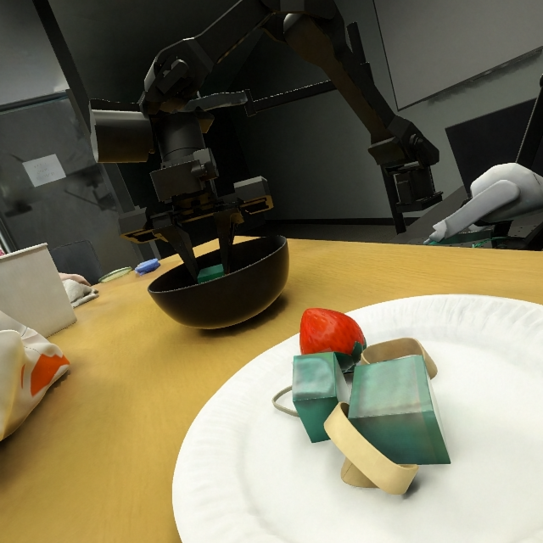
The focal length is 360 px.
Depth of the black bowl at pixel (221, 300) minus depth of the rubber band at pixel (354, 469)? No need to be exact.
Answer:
Approx. 20 centimeters
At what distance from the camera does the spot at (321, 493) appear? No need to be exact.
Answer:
Approx. 16 centimeters
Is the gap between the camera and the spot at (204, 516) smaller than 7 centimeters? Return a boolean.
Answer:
False
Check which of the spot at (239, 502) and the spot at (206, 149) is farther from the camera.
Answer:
The spot at (206, 149)
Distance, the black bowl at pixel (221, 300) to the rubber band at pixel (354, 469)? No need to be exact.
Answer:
Approx. 22 centimeters
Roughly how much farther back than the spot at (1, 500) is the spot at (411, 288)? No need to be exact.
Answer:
Approx. 11 centimeters
